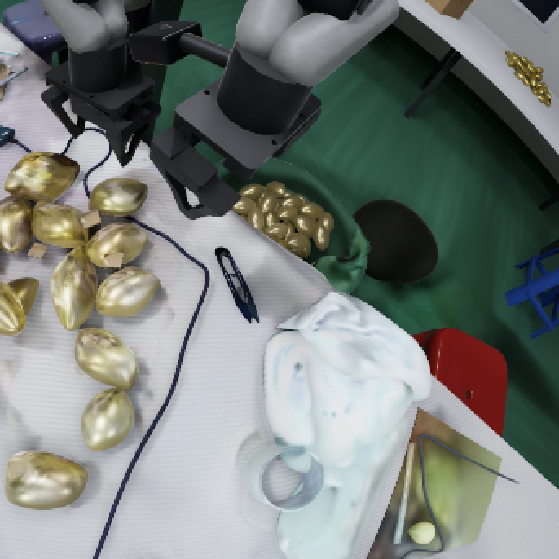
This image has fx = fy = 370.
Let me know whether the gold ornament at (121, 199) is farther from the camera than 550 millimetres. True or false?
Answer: false
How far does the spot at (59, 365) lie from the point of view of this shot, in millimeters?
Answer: 368 millimetres
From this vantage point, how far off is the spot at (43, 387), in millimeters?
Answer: 351 millimetres
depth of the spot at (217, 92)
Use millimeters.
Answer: 216 millimetres
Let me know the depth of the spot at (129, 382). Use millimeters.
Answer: 369 millimetres
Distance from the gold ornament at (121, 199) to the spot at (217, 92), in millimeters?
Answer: 274 millimetres
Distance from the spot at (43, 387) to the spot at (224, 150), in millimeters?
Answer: 344 millimetres
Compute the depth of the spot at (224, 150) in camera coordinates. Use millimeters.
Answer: 206 millimetres
